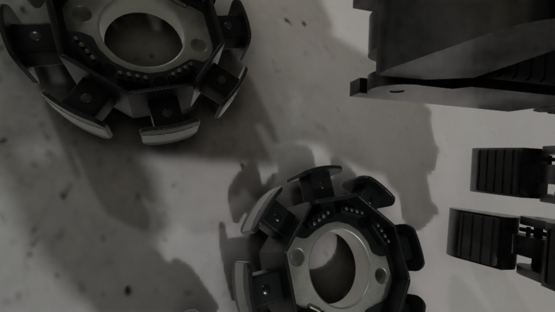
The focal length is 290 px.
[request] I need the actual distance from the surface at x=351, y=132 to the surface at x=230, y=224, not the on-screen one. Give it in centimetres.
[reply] That's roughly 8.5 centimetres.
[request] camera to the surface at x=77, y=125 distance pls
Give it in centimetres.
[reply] Somewhere near 11.2 centimetres.
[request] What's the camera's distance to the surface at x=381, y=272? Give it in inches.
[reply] I'd say 5.1 inches.
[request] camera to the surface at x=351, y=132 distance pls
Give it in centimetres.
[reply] 16.4 centimetres or so.
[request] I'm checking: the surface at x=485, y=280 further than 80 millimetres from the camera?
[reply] yes
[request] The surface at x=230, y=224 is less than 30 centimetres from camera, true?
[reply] yes
